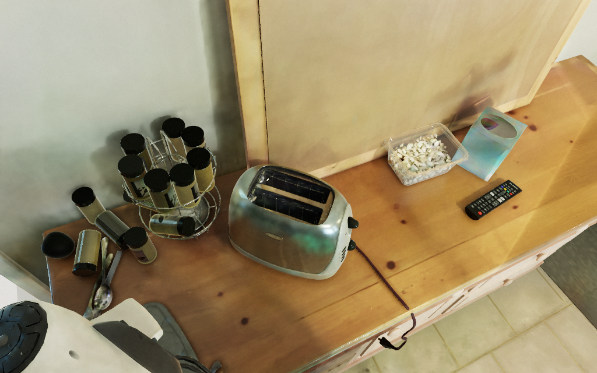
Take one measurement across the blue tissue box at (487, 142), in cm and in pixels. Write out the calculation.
True span ~ 16.8 cm
Endpoints: (469, 171), (506, 114)
Apparent span = sqrt((506 - 469)**2 + (171 - 114)**2) = 68 px
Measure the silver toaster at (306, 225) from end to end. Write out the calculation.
True span ~ 27.5 cm
Endpoints: (230, 201), (355, 242)
Apparent span = sqrt((355 - 230)**2 + (242 - 201)**2) = 132 px
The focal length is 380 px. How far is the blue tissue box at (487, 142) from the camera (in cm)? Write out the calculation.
Depth = focal length * true span / apparent span = 380 * 16.8 / 68 = 93.9 cm
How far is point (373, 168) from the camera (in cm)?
102.3
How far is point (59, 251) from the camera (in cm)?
79.3
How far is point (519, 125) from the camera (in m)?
0.96
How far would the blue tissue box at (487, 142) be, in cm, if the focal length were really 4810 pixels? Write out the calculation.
Depth = focal length * true span / apparent span = 4810 * 16.8 / 68 = 1188.4 cm
